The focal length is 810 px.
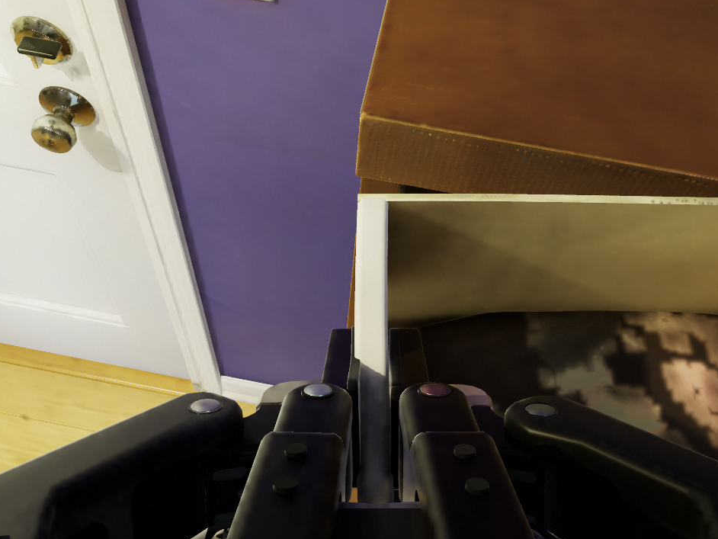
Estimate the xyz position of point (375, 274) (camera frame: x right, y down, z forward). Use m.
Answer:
(0.003, 0.001, 0.171)

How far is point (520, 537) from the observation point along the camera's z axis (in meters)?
0.09

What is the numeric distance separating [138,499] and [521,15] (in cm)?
22.3

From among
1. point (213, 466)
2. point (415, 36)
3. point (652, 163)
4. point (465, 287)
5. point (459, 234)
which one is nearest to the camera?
point (213, 466)

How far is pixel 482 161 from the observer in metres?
0.27

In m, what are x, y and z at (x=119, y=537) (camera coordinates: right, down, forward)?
(-0.035, 0.039, 0.120)

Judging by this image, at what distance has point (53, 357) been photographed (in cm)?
177.6

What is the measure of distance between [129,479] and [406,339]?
2.87 inches

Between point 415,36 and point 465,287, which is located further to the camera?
point 415,36

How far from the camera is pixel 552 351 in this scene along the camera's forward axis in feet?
0.75

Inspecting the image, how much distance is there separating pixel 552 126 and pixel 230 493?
0.18 metres

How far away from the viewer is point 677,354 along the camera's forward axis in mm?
227

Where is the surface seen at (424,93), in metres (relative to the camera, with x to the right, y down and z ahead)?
(0.022, -0.058, 0.269)

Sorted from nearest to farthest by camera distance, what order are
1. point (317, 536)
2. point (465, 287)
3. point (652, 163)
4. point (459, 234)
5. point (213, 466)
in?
1. point (317, 536)
2. point (213, 466)
3. point (459, 234)
4. point (465, 287)
5. point (652, 163)

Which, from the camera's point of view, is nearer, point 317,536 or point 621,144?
point 317,536

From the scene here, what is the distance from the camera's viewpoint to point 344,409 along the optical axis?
5.33 inches

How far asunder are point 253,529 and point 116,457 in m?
0.03

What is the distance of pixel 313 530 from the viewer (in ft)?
0.31

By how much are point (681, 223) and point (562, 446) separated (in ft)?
0.28

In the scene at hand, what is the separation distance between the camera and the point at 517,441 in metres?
0.13

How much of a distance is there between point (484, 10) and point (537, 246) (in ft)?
0.41

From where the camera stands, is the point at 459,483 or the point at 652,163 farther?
the point at 652,163

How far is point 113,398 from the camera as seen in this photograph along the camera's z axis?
175.3cm
